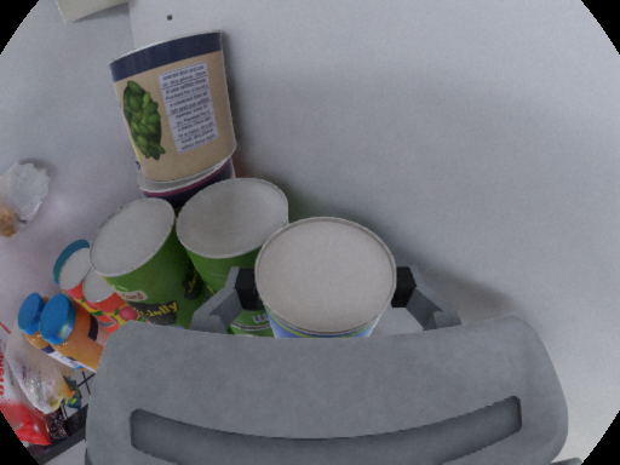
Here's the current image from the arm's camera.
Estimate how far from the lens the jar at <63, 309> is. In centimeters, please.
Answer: Roughly 24.3 cm from the viewpoint.
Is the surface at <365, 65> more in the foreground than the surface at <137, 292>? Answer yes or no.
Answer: yes
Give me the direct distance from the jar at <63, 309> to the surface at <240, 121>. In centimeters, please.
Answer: About 41.1 cm.
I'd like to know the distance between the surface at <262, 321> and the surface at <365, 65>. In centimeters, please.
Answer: That's roughly 21.5 cm.
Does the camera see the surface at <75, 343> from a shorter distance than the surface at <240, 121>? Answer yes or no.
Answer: no
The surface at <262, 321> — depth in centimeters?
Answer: 21.7 cm or so.
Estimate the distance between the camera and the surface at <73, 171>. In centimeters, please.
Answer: 38.0 cm or so.
